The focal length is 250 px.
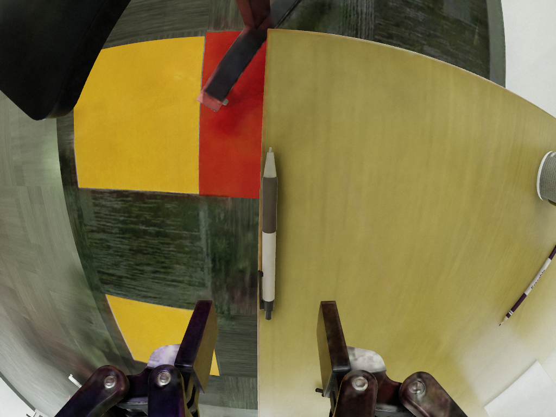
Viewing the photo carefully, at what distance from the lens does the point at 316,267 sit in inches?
7.51

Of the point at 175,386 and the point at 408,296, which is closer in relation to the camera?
the point at 175,386

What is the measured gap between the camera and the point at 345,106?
15.0 cm

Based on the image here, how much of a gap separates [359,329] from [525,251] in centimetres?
23.0

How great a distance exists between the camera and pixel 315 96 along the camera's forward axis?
14.8 centimetres

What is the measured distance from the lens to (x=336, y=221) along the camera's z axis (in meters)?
0.177

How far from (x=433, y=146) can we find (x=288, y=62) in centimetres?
11.8

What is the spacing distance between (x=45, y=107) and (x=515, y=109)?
0.347m

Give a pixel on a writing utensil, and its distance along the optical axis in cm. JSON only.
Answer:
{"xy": [515, 305], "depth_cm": 22.4}

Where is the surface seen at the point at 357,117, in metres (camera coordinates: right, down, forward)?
(0.052, -0.059, 0.152)

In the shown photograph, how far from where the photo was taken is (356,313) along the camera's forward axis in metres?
0.210

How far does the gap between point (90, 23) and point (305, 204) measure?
0.171 m

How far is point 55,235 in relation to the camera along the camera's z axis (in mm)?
1004

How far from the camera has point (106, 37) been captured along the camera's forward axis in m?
0.092

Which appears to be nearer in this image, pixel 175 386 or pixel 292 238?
pixel 175 386

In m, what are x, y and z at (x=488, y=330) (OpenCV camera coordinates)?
(0.303, 0.176, 0.242)

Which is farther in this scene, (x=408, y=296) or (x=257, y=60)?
(x=257, y=60)

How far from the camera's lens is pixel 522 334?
10.42 inches
